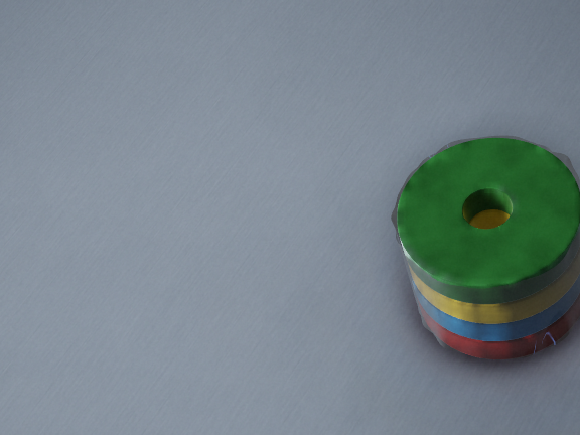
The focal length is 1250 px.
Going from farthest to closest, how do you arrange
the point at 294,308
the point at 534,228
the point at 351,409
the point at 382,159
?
the point at 382,159 → the point at 294,308 → the point at 351,409 → the point at 534,228

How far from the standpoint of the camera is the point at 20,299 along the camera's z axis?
13.60 inches

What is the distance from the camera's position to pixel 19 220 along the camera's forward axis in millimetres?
363

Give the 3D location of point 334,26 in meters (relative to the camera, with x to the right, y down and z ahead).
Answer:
(0.014, -0.058, 0.380)

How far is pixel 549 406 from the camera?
0.290m

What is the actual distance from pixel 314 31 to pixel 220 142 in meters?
0.048

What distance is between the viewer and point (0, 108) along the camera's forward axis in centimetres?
39.3

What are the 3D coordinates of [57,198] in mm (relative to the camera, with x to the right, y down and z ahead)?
(-68, -5, 365)

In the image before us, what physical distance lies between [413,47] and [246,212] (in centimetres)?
7.2

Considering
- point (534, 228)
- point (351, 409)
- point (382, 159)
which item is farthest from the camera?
point (382, 159)

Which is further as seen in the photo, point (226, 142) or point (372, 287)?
point (226, 142)

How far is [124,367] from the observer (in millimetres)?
324

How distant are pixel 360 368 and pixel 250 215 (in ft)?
0.195

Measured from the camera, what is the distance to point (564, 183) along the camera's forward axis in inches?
11.23

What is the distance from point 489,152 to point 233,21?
12.5 centimetres

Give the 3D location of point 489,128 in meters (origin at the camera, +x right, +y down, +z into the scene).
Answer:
(0.055, -0.024, 0.342)

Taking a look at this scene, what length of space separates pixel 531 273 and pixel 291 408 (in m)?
0.070

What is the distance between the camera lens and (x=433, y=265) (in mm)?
281

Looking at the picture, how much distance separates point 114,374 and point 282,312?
4.6 centimetres

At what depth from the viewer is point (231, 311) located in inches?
12.86

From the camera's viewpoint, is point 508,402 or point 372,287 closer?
point 508,402

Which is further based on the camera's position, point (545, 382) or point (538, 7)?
point (538, 7)

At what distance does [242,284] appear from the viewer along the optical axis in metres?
0.331
